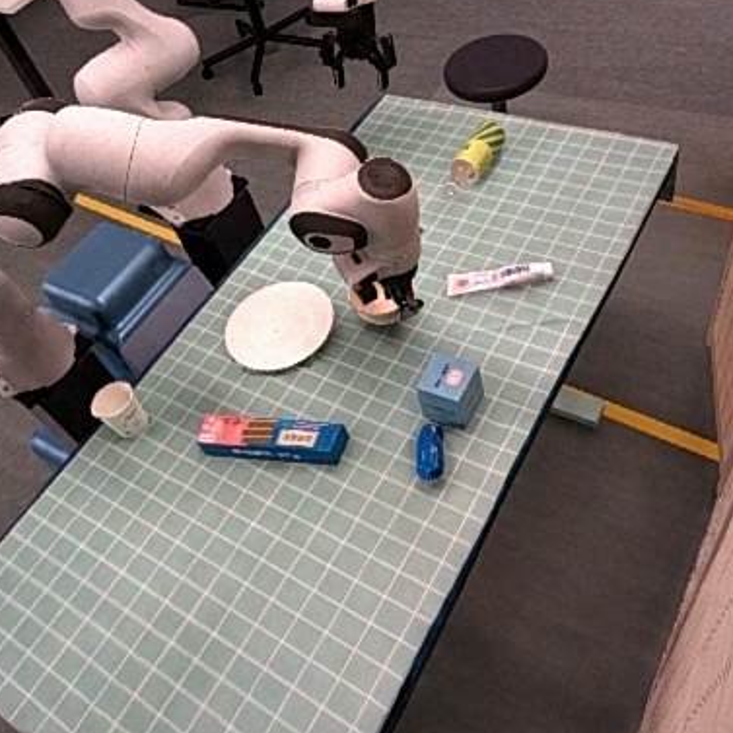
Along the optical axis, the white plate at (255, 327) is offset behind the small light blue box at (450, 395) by 0.27 m.
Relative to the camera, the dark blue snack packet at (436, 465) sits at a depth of 1.08 m.
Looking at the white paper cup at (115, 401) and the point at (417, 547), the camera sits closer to the point at (417, 547).
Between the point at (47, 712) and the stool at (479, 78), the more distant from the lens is the stool at (479, 78).
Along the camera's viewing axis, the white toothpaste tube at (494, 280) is 1.29 m out.
